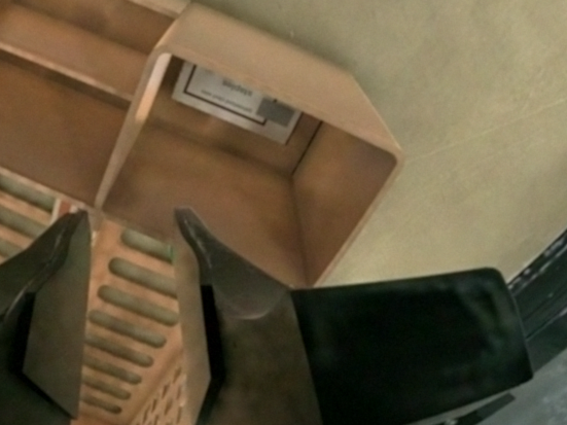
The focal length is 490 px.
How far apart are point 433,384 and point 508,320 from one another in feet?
0.033

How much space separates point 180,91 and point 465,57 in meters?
0.140

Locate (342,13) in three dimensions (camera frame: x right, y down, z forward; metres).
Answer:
(0.030, -0.087, 0.211)

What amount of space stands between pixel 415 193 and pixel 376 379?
0.240m

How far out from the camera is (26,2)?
0.191 m

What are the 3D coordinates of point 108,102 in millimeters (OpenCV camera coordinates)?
(-83, -53, 222)

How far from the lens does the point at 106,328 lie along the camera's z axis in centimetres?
30.6

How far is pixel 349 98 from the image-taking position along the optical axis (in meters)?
0.174

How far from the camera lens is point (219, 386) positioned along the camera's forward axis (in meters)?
0.083

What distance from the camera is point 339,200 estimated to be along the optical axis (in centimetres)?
18.6

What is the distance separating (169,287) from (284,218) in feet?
0.363

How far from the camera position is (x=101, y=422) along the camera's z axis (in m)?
0.363

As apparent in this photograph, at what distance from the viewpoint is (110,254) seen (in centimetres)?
27.1

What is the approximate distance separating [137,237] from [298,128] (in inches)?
4.34

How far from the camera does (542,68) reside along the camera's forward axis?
232mm

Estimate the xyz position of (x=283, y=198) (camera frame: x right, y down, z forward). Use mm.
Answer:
(0, -7, 231)

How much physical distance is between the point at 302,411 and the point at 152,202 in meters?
0.148

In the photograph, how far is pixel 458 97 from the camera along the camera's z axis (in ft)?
0.779
